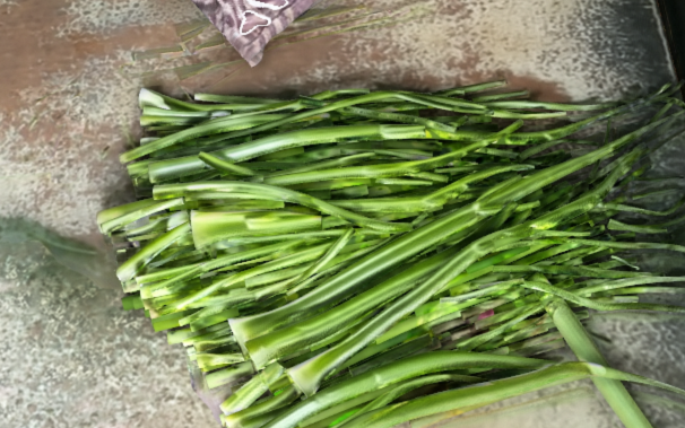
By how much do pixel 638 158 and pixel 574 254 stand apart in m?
0.096

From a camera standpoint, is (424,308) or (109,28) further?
(109,28)

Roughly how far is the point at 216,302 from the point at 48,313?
0.125m

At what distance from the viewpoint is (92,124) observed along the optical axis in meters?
0.974

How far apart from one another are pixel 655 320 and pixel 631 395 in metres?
0.057

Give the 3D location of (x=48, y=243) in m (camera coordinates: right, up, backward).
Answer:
(-0.209, -0.021, -0.933)

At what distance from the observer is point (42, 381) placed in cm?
88.8

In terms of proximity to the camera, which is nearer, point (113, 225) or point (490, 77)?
point (113, 225)

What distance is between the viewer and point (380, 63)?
0.985 meters

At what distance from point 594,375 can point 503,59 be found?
0.861 feet

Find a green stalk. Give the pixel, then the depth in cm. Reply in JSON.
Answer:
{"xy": [317, 375], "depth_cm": 84.8}

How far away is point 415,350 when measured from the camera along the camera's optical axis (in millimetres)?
868

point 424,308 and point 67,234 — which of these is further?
point 67,234

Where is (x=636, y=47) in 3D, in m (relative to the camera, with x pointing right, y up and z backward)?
(0.220, 0.124, -0.980)

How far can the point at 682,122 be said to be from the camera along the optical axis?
3.119 feet

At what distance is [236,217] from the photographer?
865 millimetres

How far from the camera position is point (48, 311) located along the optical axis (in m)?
0.910

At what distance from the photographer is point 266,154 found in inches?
35.69
